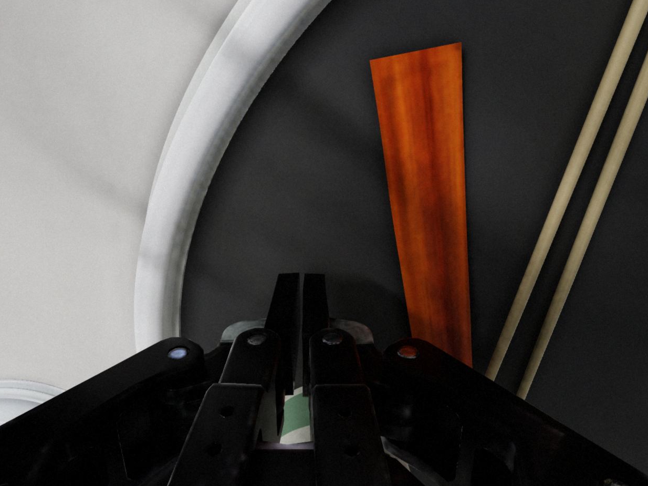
[request] From the camera, how far is the stick at pixel (619,54)?
[reply] 14.2 cm.
[request] is the point at (200,436) more distant from the lens than the point at (43,13)
Return a boolean.
[reply] False
[request] Is the orange strip at pixel (411,83) less than 6 cm from the camera? Return a boolean.
[reply] False
[request] distance camera the point at (200,44)
[reply] 16.0 cm.
[request] What's the depth to the point at (611,361)?
[reply] 21.9 cm.
[request] Estimate depth: the point at (295,397).
[reply] 21.6 cm.
[request] What's the z-distance of the point at (546,400) from the camera?
[reply] 23.2 cm.
[request] The point at (474,318) — depth?
[reply] 20.2 cm.
